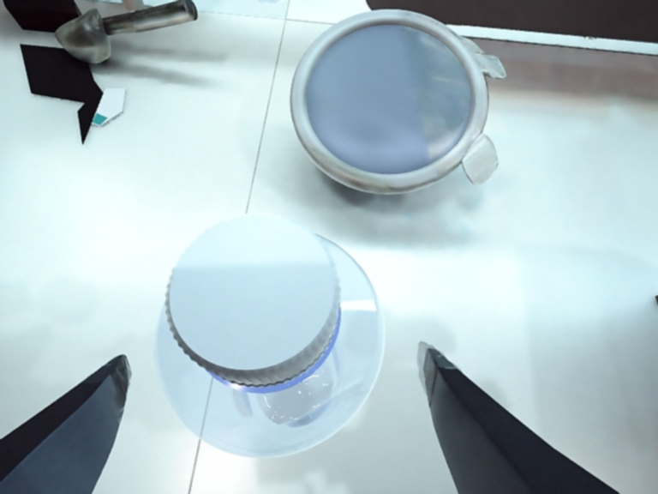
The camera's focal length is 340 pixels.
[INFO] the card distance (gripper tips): 39.9 cm
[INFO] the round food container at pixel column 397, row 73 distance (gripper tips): 26.8 cm
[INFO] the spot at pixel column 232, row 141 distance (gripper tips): 31.0 cm
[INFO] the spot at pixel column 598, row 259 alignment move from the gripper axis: right 28.6 cm, down 8.4 cm
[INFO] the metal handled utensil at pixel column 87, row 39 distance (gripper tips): 44.1 cm
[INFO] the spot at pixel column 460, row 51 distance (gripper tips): 29.5 cm
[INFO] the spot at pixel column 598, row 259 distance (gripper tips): 35.2 cm
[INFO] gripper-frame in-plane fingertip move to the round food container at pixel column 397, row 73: right 9.0 cm, up 7.3 cm
